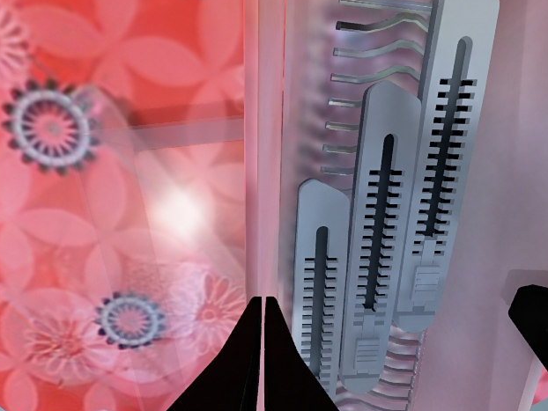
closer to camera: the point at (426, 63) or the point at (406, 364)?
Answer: The point at (426, 63)
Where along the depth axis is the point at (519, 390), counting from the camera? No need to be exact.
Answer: 12 cm
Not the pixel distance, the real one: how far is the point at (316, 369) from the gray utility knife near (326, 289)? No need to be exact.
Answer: 5 cm
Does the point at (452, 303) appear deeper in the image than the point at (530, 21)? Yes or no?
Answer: Yes
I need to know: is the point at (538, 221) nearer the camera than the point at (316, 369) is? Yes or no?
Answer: Yes
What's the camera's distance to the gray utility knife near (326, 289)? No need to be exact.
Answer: 14 cm
